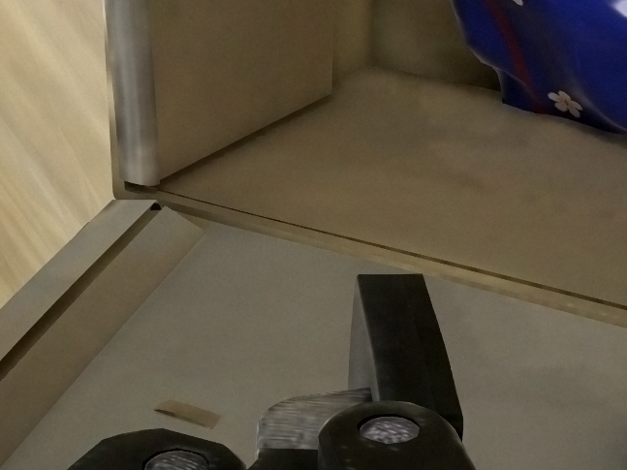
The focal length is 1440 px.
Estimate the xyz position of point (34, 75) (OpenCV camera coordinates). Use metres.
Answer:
(-0.086, -0.049, 0.446)

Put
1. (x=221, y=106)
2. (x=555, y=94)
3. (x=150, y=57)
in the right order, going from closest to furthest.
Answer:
(x=150, y=57) → (x=221, y=106) → (x=555, y=94)

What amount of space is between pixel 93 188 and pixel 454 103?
0.145 metres

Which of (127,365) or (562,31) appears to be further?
(562,31)

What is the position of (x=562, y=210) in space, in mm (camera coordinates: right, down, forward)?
(49, -5, 284)

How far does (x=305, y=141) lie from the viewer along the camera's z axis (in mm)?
317

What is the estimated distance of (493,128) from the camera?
1.084 feet

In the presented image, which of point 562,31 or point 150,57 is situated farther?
point 562,31

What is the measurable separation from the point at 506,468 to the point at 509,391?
1.6 cm

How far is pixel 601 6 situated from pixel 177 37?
0.085 meters

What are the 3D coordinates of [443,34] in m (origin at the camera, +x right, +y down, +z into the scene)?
(0.033, -0.050, 0.360)

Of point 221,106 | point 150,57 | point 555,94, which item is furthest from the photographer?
point 555,94

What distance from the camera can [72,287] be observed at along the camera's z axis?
0.266 m

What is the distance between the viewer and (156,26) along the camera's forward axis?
276 mm

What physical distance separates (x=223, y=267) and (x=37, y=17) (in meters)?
0.197

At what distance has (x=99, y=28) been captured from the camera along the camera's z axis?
42.6 centimetres

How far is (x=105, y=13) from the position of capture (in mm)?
275

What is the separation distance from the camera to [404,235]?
270mm

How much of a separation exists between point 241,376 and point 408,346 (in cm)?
10.2

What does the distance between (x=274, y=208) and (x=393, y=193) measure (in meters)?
0.026

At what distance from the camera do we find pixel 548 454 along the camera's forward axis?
222 millimetres

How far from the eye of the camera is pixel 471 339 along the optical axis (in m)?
0.243
